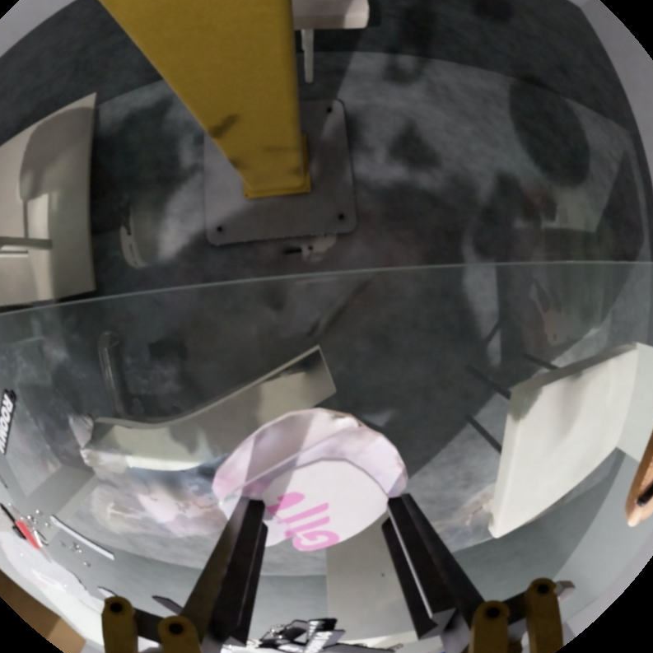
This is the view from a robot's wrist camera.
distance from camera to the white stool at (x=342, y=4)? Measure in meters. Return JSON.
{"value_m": 0.329}
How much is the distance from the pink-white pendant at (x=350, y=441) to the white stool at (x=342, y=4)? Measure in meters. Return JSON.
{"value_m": 0.730}
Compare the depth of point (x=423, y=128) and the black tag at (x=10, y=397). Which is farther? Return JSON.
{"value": "point (x=423, y=128)"}
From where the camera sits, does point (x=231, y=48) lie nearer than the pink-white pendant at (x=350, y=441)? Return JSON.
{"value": false}
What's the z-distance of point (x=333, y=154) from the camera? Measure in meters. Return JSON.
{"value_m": 0.758}
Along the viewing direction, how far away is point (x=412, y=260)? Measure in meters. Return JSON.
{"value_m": 0.864}
